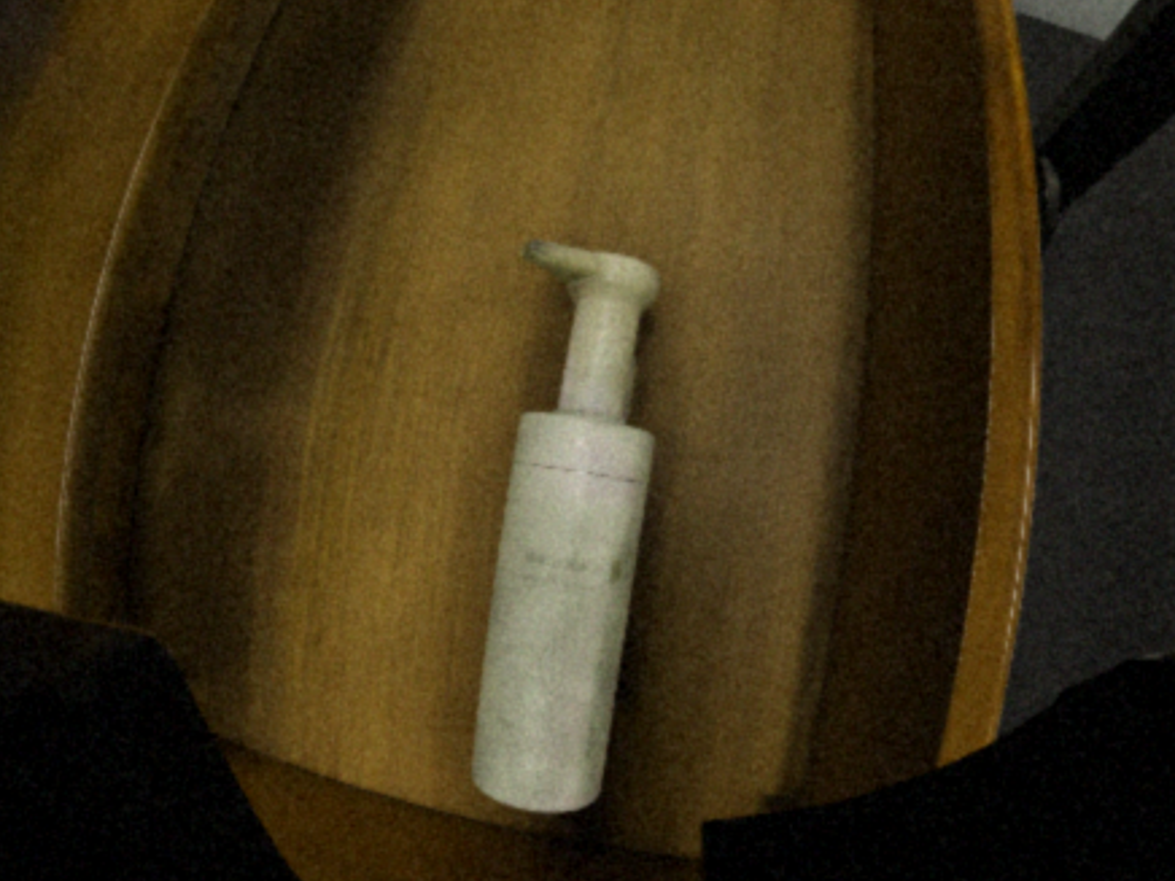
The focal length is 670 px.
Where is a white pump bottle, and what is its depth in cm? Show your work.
Position in the image: (556, 540)
Edge pixels: (491, 600), (627, 622)
Size in the image = √((627 - 491)² + (622 - 600)²) = 138 px
Physical size ≈ 4.3 cm
Distance from the camera = focal length × physical size / size in the image = 670 × 4.3 / 138 = 20.9 cm
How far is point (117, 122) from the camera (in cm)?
13.3
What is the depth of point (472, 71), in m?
0.26
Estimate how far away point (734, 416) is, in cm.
24.2
